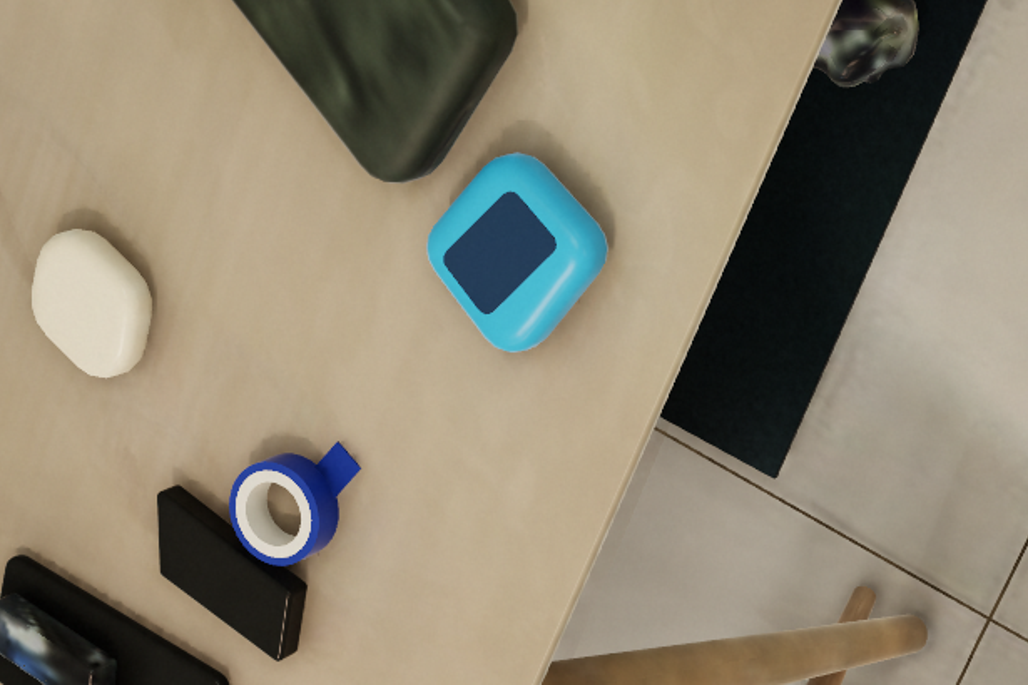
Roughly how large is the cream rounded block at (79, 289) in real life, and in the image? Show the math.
Physical size ≈ 6.9 cm
Edges: (40, 250), (143, 353)
Apparent size = √((143 − 40)² + (353 − 250)²) = 146 px
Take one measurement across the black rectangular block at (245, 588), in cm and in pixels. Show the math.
Physical size ≈ 8.8 cm
Edges: (157, 519), (300, 630)
Apparent size = √((300 − 157)² + (630 − 519)²) = 181 px
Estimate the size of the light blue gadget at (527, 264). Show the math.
Physical size ≈ 6.8 cm
Edges: (459, 195), (571, 308)
Apparent size = √((571 − 459)² + (308 − 195)²) = 159 px
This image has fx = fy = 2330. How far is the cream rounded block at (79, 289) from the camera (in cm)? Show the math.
Distance = focal length × physical size / apparent size = 2330 × 6.9 / 146 = 110.1 cm
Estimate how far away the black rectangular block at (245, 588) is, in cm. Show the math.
Distance = focal length × physical size / apparent size = 2330 × 8.8 / 181 = 113.3 cm
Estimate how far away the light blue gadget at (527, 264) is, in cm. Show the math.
Distance = focal length × physical size / apparent size = 2330 × 6.8 / 159 = 99.6 cm
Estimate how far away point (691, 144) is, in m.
0.975
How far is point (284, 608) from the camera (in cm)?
109.4
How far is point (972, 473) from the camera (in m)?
1.750
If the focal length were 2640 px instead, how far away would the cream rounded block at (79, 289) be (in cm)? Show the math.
Distance = focal length × physical size / apparent size = 2640 × 6.9 / 146 = 124.8 cm
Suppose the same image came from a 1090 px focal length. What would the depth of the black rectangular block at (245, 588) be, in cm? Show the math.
Distance = focal length × physical size / apparent size = 1090 × 8.8 / 181 = 53.0 cm
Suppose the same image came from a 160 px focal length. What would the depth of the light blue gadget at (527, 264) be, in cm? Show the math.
Distance = focal length × physical size / apparent size = 160 × 6.8 / 159 = 6.8 cm
